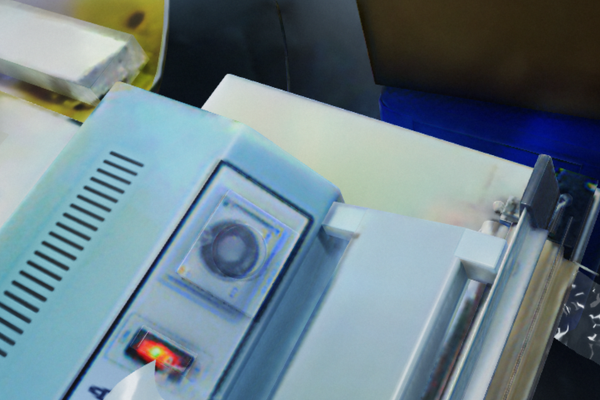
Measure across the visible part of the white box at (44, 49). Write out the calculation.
Physical span ≈ 8.4 cm
Opposite edges: (32, 84), (57, 13)
Span in the image = √((57 − 32)² + (84 − 13)²) = 75 px
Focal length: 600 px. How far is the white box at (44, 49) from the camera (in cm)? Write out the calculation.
Depth = focal length × physical span ÷ span in the image = 600 × 8.4 ÷ 75 = 67.2 cm
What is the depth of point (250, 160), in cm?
34.1
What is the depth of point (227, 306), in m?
0.32
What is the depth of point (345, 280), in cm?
31.9
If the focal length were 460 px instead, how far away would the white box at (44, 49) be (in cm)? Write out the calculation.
Depth = focal length × physical span ÷ span in the image = 460 × 8.4 ÷ 75 = 51.5 cm
